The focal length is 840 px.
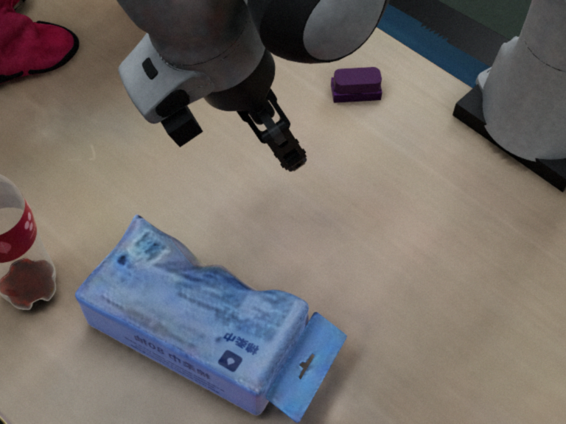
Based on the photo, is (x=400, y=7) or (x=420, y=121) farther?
(x=400, y=7)

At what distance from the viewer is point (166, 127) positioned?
2.384ft

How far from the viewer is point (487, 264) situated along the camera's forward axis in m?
0.96

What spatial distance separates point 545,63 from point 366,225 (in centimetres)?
26.9

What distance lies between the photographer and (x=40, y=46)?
1091 millimetres

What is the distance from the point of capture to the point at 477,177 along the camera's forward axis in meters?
1.02

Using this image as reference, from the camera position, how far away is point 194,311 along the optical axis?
2.751ft

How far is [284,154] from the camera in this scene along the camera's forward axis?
0.79 metres

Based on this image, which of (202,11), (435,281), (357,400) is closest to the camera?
(202,11)

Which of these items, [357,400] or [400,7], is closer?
[357,400]

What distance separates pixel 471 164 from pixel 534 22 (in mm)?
203

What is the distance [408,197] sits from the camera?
1005mm

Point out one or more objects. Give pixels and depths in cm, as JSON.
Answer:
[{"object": "bottle", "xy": [13, 260], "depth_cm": 82.0}, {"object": "purple block", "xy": [349, 89], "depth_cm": 106.6}]

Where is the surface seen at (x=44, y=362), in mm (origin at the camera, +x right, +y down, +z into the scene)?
(-249, 158, 881)

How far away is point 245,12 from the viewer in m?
0.68

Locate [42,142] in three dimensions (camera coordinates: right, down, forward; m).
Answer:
(-0.297, -0.086, 1.039)

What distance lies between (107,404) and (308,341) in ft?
0.70

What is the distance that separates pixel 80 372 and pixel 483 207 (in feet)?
1.64
